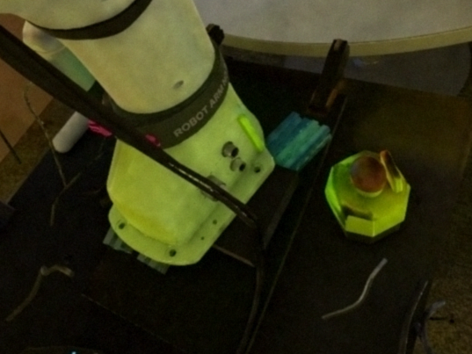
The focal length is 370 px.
> Hey, how wide's the stop button?
82mm
